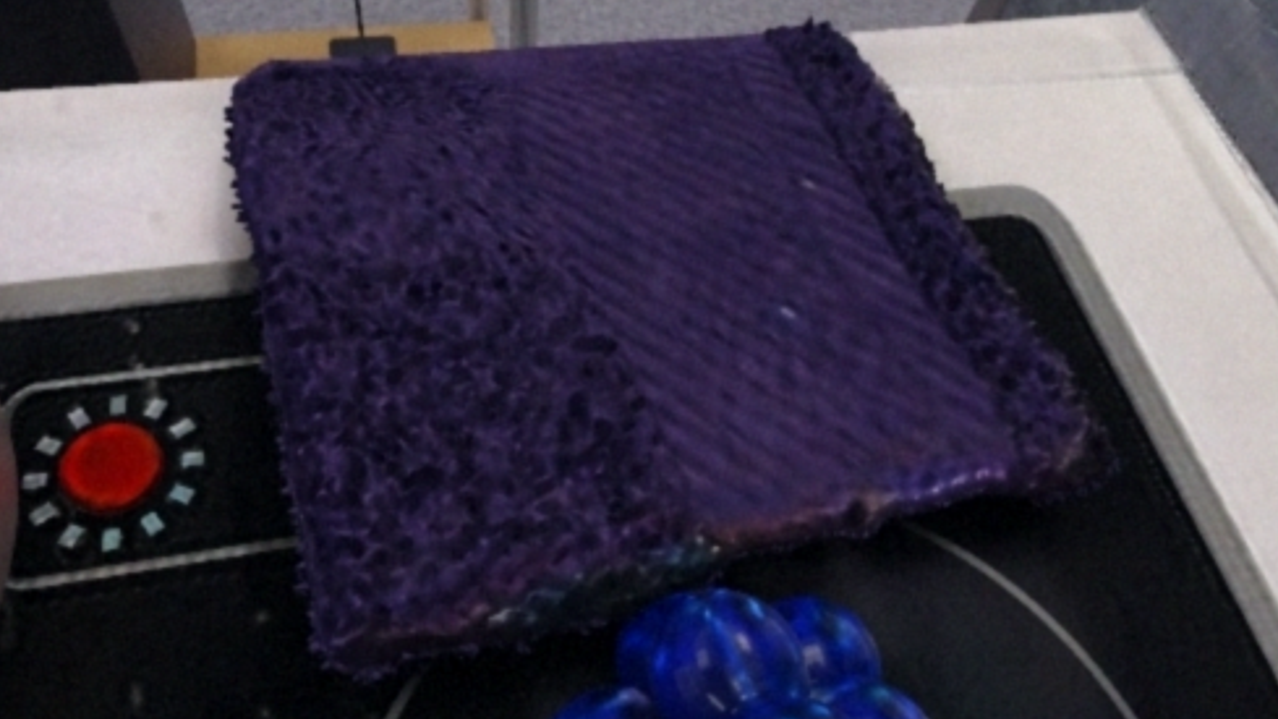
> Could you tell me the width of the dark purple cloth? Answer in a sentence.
The dark purple cloth is approximately 103 mm in width.
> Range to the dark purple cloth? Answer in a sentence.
The distance from the camera to the dark purple cloth comes out to 133 mm.
